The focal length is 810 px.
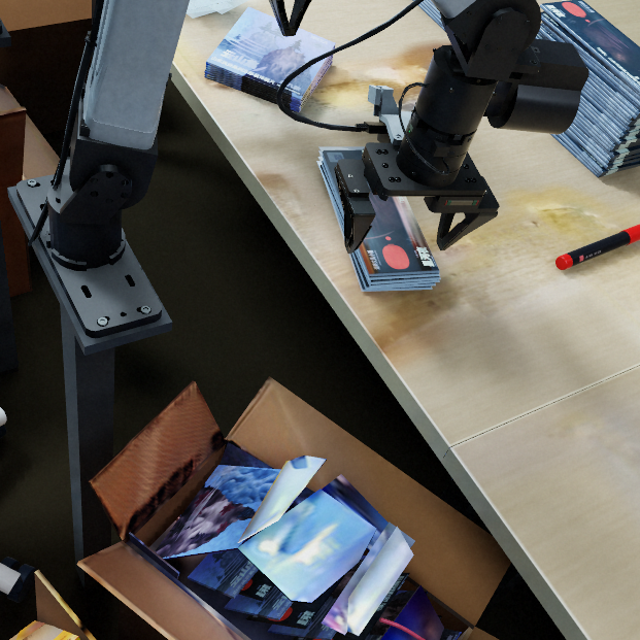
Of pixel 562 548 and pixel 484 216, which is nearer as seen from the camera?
pixel 562 548

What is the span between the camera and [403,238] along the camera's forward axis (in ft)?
2.712

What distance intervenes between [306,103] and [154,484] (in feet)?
1.613

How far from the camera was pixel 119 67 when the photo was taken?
0.588 metres

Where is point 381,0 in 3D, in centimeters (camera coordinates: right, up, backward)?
(9.2, 47.4, -121.5)

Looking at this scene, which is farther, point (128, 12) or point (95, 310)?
point (95, 310)

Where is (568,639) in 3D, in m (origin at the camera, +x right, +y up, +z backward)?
(0.197, -0.254, -0.636)

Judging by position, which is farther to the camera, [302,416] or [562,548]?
[302,416]

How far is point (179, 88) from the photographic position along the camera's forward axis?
100.3cm

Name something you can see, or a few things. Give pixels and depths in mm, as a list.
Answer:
- black marker [613,239]: 922 mm

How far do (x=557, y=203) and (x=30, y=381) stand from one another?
101.9cm

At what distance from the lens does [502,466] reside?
0.705m

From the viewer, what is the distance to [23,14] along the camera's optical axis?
1.785 meters

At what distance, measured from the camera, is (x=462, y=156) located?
70.2 centimetres

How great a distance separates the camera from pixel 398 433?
160.9 centimetres

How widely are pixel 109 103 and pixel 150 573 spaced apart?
1.587 feet

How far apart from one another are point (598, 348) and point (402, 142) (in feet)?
0.991

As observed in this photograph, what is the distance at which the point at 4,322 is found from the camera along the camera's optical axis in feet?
4.612
